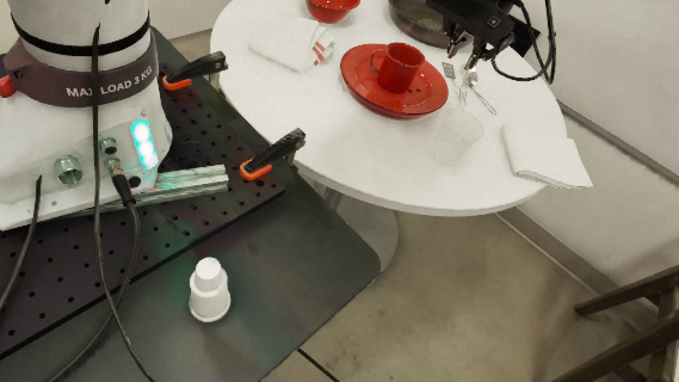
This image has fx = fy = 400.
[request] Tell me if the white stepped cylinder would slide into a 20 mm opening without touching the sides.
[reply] no
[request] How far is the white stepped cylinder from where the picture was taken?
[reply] about 374 mm
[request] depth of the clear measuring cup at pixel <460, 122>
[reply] about 807 mm
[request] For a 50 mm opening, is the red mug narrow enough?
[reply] no
